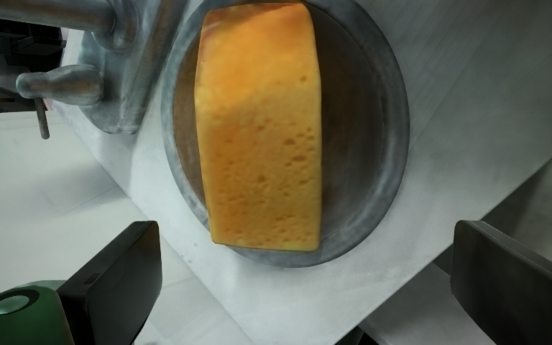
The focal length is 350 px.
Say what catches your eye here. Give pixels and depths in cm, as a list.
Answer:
- orange block (251,141): 14.9 cm
- tap knob (59,80): 21.9 cm

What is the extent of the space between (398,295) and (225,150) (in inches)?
10.96

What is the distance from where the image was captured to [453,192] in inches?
6.18

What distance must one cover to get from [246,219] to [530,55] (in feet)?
0.448

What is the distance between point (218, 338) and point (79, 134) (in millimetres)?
206

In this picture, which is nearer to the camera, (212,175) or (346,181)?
(212,175)

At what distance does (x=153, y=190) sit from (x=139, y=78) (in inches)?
3.27

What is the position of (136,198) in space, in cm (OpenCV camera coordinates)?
(-11.0, 2.1, 27.8)

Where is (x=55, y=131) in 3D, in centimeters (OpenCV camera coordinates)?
(-18.5, -3.4, 29.5)

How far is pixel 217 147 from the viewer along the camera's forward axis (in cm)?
15.2

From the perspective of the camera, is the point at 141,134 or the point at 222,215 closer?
the point at 222,215

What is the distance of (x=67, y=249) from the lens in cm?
22.4

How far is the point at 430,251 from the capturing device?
16.7cm

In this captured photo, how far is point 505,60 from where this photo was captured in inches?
5.42

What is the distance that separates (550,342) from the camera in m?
0.064

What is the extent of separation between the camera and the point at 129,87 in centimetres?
23.4

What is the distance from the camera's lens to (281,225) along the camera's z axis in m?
0.177
